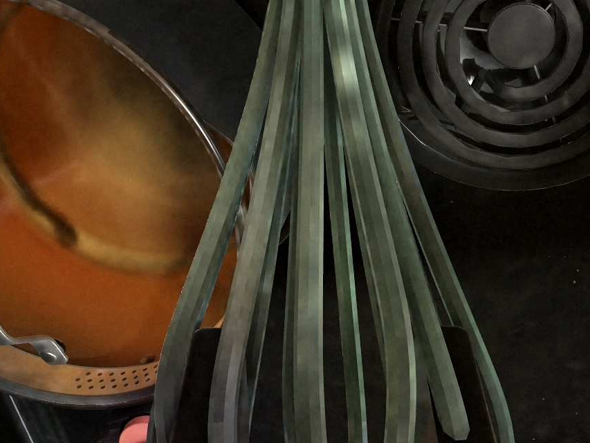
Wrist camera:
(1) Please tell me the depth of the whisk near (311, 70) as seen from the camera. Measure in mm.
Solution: 102 millimetres.
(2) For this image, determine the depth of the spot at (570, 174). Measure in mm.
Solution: About 434 millimetres.
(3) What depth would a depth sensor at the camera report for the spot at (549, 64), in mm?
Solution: Maybe 441 millimetres.
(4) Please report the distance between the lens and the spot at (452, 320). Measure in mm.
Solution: Approximately 104 millimetres.
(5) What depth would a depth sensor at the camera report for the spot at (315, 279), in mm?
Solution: The camera is 84 millimetres from the spot at (315, 279).
